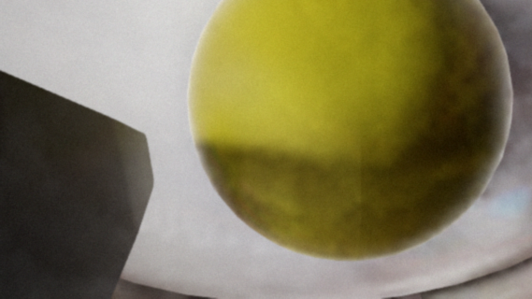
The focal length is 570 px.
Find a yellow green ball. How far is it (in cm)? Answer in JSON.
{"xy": [324, 87], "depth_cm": 8.3}
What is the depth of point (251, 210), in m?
0.096
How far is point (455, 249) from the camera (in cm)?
17.0
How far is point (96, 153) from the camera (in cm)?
7.9
